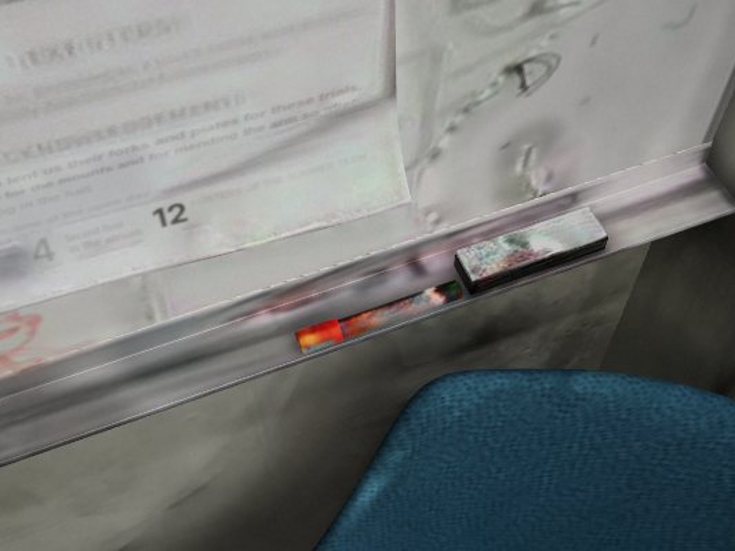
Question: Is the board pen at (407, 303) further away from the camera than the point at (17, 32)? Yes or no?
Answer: Yes.

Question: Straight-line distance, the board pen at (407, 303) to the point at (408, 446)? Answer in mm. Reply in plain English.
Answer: About 134 mm, straight-line.

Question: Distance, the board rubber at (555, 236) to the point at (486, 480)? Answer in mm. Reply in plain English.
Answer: About 236 mm, straight-line.

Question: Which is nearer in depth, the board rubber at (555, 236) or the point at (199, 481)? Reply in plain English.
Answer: the board rubber at (555, 236)

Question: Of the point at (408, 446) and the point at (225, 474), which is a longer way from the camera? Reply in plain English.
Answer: The point at (225, 474) is deeper.

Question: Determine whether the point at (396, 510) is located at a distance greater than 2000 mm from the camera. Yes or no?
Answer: No.

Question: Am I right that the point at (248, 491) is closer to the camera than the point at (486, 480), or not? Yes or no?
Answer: No.

